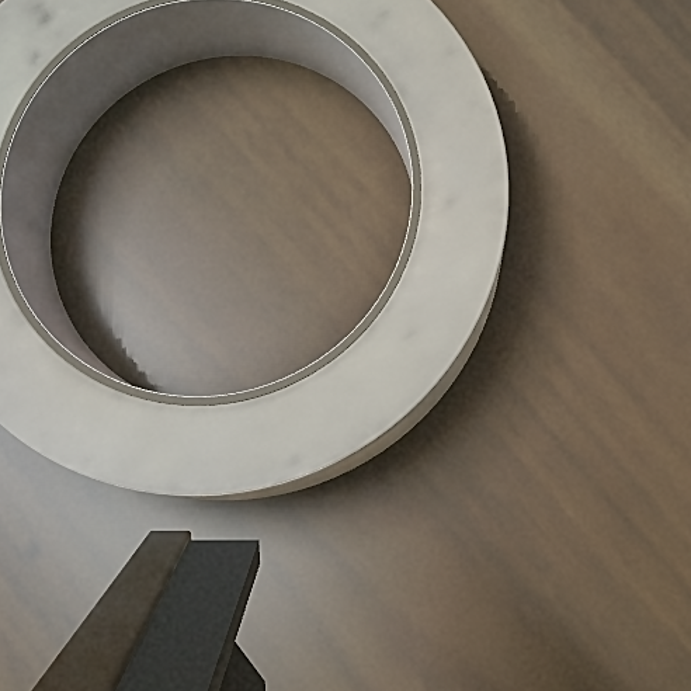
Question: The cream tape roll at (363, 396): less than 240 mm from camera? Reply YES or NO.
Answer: YES

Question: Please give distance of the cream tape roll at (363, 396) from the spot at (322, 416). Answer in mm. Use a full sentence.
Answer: The Euclidean distance from the cream tape roll at (363, 396) to the spot at (322, 416) measures 8 mm.

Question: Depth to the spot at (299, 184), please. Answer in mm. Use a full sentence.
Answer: From where the picture was taken, the spot at (299, 184) is about 222 mm away.

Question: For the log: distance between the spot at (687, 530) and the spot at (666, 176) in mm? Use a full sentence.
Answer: Taking depth into account, the spot at (687, 530) and the spot at (666, 176) are 73 mm apart.

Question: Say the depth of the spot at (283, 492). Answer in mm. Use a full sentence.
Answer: The distance between the lens and the spot at (283, 492) is 206 mm.

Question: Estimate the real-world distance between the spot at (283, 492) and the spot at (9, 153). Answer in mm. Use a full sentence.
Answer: The segment joining the spot at (283, 492) and the spot at (9, 153) has a length of 83 mm.

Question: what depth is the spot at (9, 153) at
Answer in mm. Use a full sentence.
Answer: The camera sees the spot at (9, 153) at a depth of 203 mm.

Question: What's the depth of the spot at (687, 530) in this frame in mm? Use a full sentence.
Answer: The distance from the camera to the spot at (687, 530) is 201 mm.

